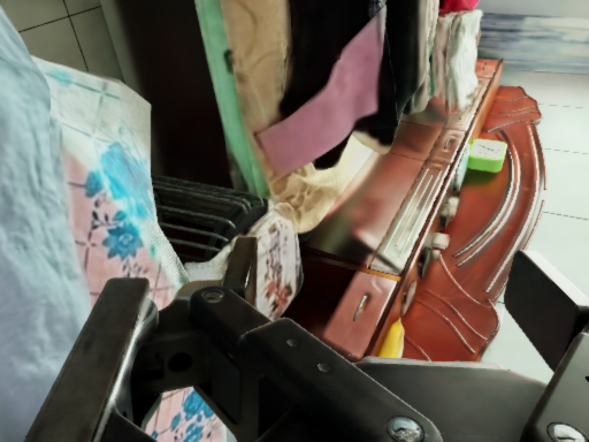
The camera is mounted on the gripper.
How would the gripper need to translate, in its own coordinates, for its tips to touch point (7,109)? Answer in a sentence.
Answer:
The move that takes the tool tip to point (7,109), in its own frame, is 184 millimetres left, 37 millimetres up and 95 millimetres forward.
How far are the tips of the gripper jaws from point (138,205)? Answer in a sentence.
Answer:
The gap between the jaw tips and point (138,205) is about 238 millimetres.
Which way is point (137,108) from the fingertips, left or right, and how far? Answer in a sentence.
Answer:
Taken left-right from the claw, point (137,108) is located 179 millimetres left.
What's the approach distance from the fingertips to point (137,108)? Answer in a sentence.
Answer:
The fingertips would draw level with point (137,108) after a forward move of 279 millimetres.
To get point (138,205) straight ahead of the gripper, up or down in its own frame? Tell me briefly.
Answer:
It's down in the gripper's frame.
